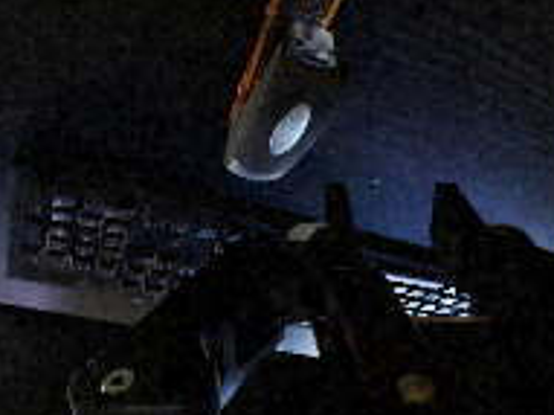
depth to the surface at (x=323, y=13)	9.8 inches.
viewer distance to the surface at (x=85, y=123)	13.4 inches.
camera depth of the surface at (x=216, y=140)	13.7 inches.
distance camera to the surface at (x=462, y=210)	5.6 inches.
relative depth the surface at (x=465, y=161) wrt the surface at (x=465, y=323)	10.2 inches.
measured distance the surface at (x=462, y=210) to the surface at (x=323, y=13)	5.9 inches.
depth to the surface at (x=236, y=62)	11.4 inches.
